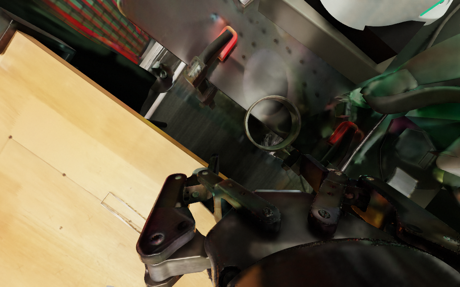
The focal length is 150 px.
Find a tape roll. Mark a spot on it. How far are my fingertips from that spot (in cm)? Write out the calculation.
Where the fingertips would meet: at (257, 156), depth ≈ 17.3 cm
Tape roll: at (282, 147), depth ≈ 23.0 cm
Forward = object depth − fingertip depth = 23.0 − 17.3 = 5.7 cm
Right of the fingertips ≈ 4.8 cm
Down from the fingertips ≈ -0.8 cm
Straight-line distance = √(forward² + right² + down²) = √(5.7² + 4.8² + (-0.8)²) = 7.5 cm
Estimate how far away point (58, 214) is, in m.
0.246
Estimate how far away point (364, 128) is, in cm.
25.1
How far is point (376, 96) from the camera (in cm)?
17.7
